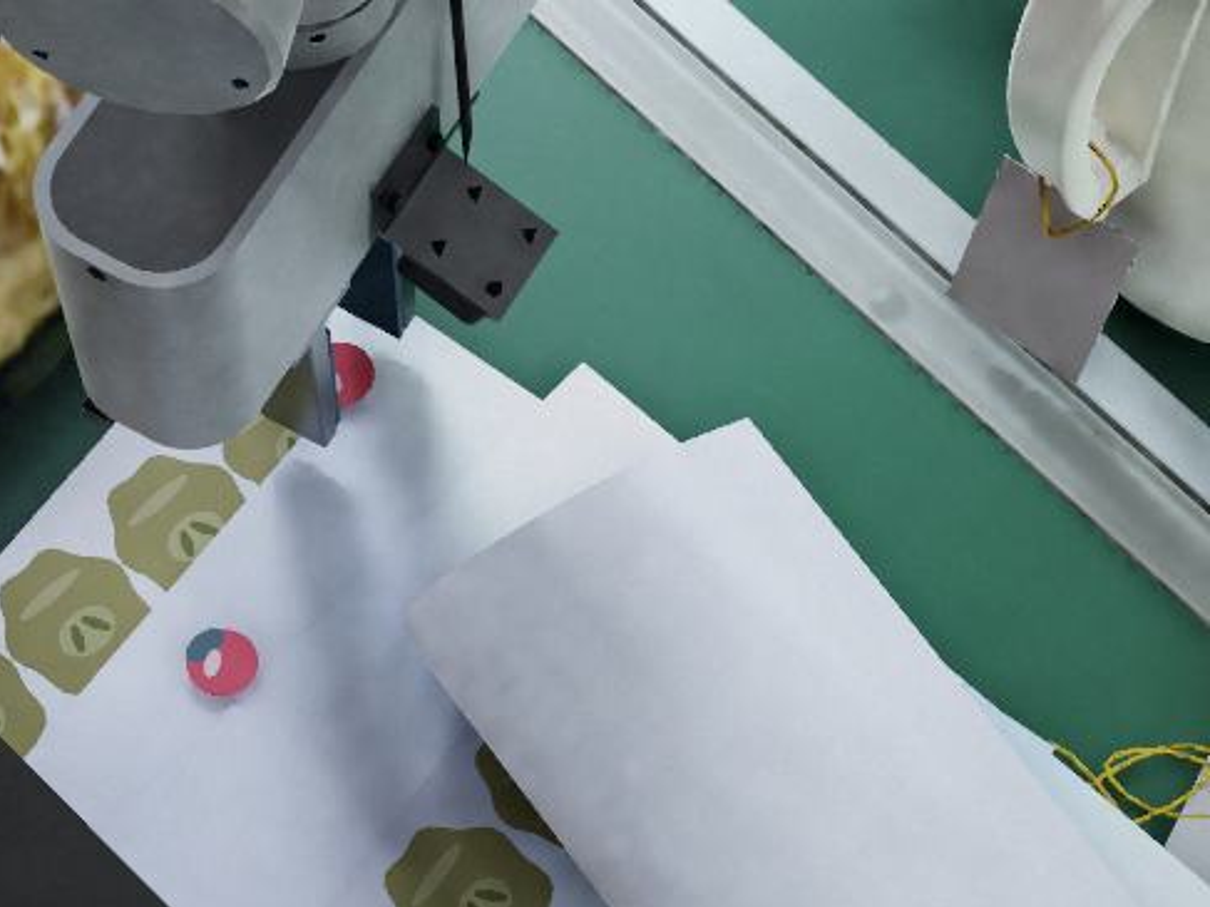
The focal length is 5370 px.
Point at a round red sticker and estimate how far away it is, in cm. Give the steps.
Position in the image: (224, 659)
Edge pixels: (186, 662), (258, 662)
Apparent size = 258 − 186 = 72 px
Real size ≈ 1.8 cm
Depth = focal length × real size ÷ apparent size = 5370 × 1.8 ÷ 72 = 134.2 cm
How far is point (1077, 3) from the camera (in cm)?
120.5
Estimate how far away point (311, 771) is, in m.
1.313
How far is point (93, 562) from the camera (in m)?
1.340
